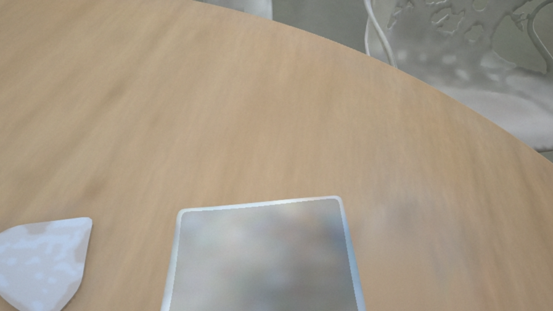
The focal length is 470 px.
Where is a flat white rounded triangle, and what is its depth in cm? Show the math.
Pixel: (31, 260)
Edges: (0, 295), (89, 217)
Apparent size = √((89 − 0)² + (295 − 217)²) = 118 px
Actual size ≈ 6.2 cm
Depth = focal length × actual size ÷ apparent size = 470 × 6.2 ÷ 118 = 24.7 cm
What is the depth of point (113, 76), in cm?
39.7
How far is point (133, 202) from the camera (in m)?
0.295
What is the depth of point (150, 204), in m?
0.295
